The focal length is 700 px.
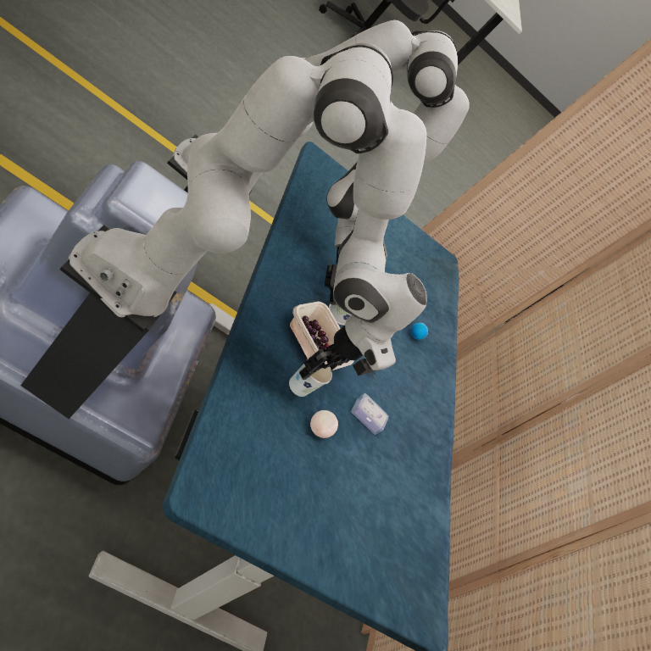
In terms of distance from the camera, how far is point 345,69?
41.42 inches

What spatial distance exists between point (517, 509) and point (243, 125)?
4.807ft

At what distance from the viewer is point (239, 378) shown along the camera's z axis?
60.76 inches

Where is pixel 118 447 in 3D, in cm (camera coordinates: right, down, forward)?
(-53.7, 31.7, 181.1)

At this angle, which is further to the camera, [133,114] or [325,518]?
[133,114]

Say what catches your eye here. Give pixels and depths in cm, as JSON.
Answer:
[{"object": "plastic box", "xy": [376, 422], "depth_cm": 170.8}, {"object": "light beige ball", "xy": [323, 427], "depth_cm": 156.0}]

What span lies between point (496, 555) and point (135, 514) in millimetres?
1061

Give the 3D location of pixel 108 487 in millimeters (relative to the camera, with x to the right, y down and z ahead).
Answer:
(-631, 473, 2036)

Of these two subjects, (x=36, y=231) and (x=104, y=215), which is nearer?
(x=104, y=215)

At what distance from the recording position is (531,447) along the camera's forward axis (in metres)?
2.195

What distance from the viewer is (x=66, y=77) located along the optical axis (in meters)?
2.847

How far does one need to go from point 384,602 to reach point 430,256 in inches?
49.06

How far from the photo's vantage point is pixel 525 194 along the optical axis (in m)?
2.417

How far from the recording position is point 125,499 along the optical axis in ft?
6.726

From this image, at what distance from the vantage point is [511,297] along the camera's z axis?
264.7 centimetres

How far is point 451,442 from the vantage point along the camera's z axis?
190.5 centimetres

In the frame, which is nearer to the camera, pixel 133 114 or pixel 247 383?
pixel 247 383

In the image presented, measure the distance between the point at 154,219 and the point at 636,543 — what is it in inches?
53.76
